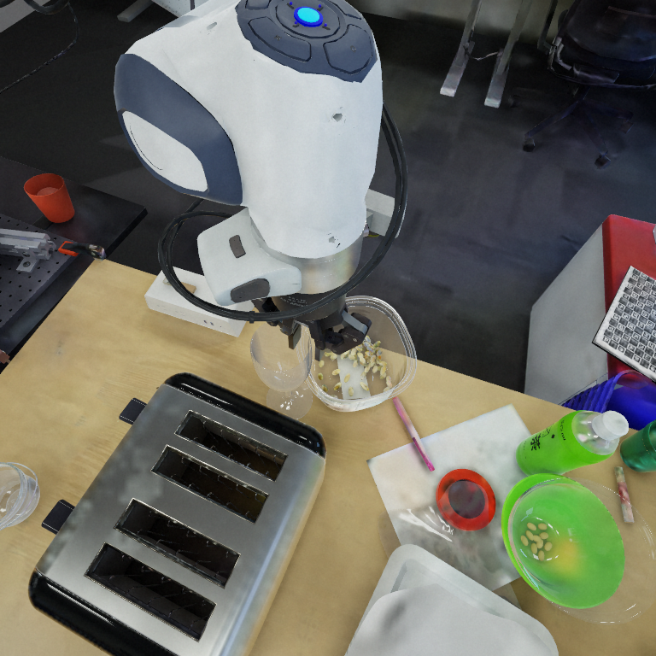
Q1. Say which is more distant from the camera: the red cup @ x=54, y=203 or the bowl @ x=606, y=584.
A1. The red cup.

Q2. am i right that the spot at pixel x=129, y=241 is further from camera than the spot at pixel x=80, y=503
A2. yes

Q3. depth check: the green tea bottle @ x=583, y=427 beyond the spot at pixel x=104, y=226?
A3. no

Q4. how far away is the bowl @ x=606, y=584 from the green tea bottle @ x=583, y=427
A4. Roughly 199 millimeters in a straight line.

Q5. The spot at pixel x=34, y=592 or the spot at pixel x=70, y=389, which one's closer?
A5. The spot at pixel x=34, y=592 is nearer.

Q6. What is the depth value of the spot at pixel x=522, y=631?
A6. Roughly 444 millimeters from the viewpoint.

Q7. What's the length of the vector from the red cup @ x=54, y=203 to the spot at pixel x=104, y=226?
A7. I'd say 100 millimeters.

